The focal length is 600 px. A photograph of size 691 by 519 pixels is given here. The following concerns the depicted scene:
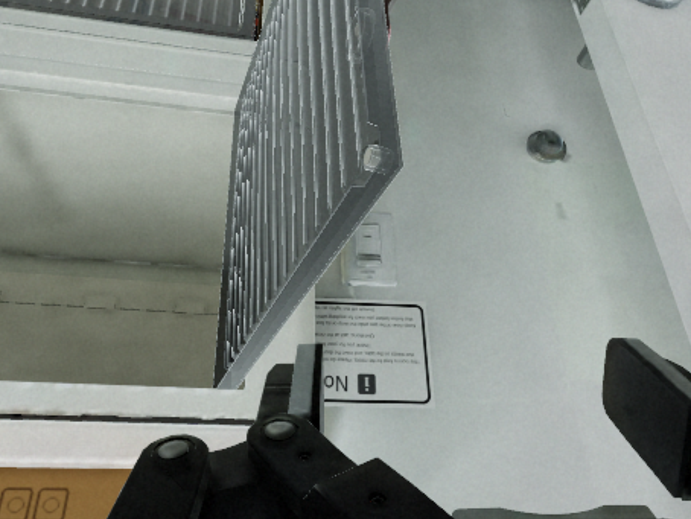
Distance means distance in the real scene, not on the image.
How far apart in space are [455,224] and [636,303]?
26.1cm

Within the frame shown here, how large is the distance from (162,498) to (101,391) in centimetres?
21.1

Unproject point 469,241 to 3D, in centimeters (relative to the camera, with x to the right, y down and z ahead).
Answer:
(17.3, -2.5, 83.2)

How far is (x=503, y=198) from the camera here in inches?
34.48

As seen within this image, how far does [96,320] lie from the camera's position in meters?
0.599

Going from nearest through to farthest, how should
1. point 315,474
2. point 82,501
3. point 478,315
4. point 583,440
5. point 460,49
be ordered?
point 315,474
point 82,501
point 583,440
point 478,315
point 460,49

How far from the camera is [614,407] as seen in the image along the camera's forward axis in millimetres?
152

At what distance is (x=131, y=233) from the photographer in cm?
59.7

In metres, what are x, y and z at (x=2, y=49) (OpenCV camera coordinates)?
(-0.222, -0.136, 0.386)

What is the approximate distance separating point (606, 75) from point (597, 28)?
0.208 ft

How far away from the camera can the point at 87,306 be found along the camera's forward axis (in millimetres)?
603

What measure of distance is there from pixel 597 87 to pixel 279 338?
0.905 meters

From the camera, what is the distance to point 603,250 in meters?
0.840

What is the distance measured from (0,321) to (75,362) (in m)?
0.086

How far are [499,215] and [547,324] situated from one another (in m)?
0.176

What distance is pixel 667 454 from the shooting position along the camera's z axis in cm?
12.8

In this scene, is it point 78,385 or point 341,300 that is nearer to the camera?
point 78,385

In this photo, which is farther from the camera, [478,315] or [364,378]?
[478,315]

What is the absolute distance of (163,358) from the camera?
23.30 inches

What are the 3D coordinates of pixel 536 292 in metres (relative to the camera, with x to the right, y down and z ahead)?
(0.254, 0.045, 0.796)

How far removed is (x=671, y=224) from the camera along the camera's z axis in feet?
1.695

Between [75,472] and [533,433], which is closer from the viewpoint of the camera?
[75,472]

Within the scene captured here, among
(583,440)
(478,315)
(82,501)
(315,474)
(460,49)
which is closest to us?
(315,474)
